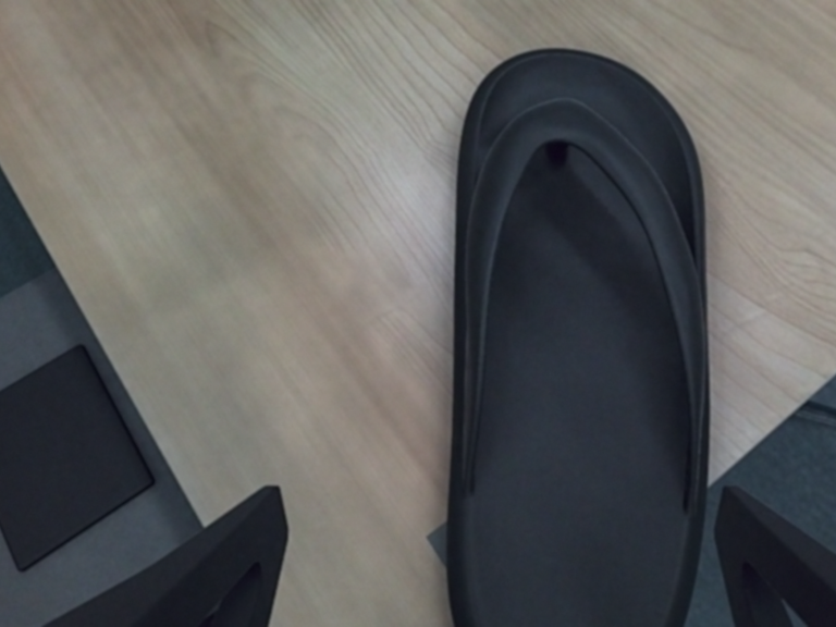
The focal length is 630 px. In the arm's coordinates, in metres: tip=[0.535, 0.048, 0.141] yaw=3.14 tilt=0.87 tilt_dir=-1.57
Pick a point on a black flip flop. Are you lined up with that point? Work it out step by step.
Black flip flop: pixel (566, 163)
Where the gripper would land if lowered vertically: (501, 536)
Gap right in the picture ≈ 0.031 m
Gap up in the picture ≈ 0.164 m
Picture right, in the arm's axes = (cos(yaw), sin(yaw)) = (cos(3.14), sin(3.14)) = (-1.000, 0.002)
Picture up, in the arm's axes = (-sin(yaw), cos(yaw)) = (-0.002, -1.000)
Move = gap right × picture right + gap up × picture up = 0.031 × (-1.000, 0.002) + 0.164 × (-0.002, -1.000) = (-0.031, -0.164) m
New position = tip + move = (0.535, 0.048) + (-0.031, -0.164) = (0.504, -0.116) m
Length of the move = √((-0.031)² + (-0.164)²) = 0.167 m
Lined up (within 0.02 m)? 0.167 ≥ 0.02, so no
